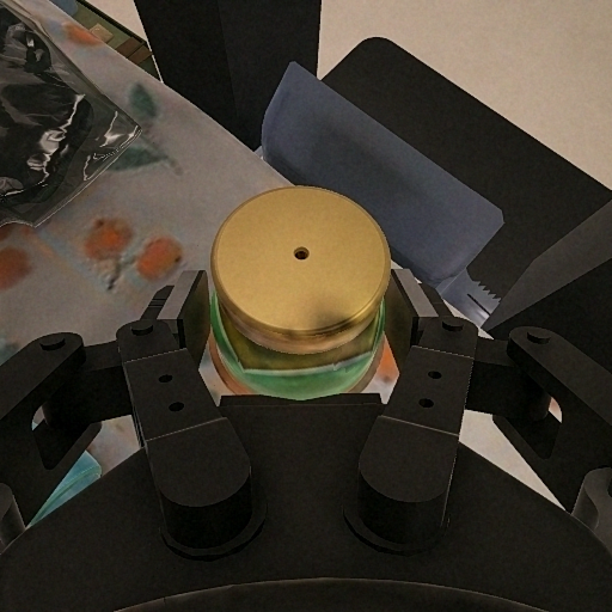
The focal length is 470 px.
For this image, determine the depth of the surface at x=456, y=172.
0.893 m from the camera.

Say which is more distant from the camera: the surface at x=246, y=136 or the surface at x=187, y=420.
Looks like the surface at x=246, y=136.

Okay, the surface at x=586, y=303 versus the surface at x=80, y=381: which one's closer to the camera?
The surface at x=80, y=381 is closer to the camera.

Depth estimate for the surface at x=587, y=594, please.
Estimated at 0.056 m.

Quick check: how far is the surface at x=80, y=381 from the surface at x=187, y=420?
Just about 0.044 m.

